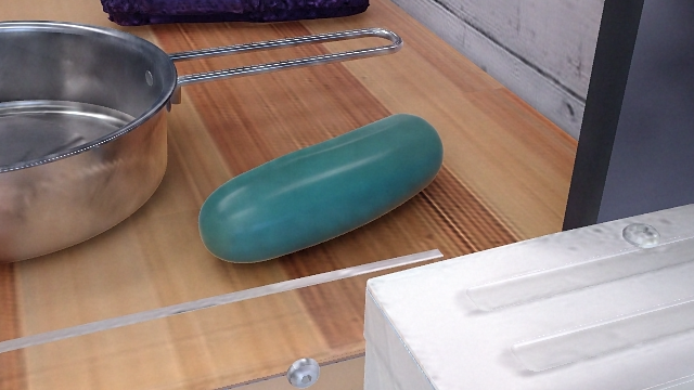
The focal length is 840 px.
What is the distance between the silver metal pan at pixel (72, 178) and the green rounded cylinder at pixel (385, 150), measured point to point? Answer: ~7.5 centimetres
Which of the surface at (339, 5) and the silver metal pan at pixel (72, 178) is at the greater distance from the camera? Answer: the surface at (339, 5)
the surface at (14, 116) or the surface at (272, 233) nearer to camera Answer: the surface at (272, 233)
